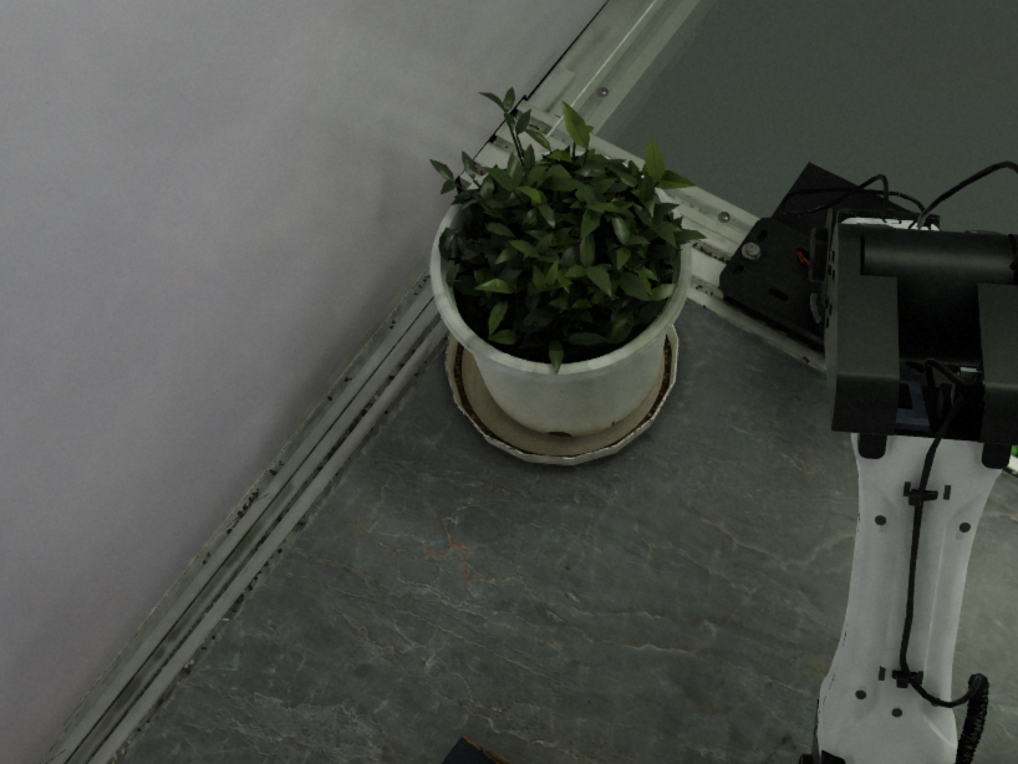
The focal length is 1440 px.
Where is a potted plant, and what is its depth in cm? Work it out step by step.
Location: (551, 302)
Opposite edges: (432, 247), (679, 312)
Size in pixels = √((679 - 432)² + (312 - 247)²) = 255 px
Physical size ≈ 16.7 cm
Distance = focal length × physical size / size in pixels = 1440 × 16.7 / 255 = 94.3 cm
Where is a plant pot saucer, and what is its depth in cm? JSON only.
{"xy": [492, 414], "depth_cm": 103.6}
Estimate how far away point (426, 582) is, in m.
0.98
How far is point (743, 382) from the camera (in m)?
1.04
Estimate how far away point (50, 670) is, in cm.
94.5
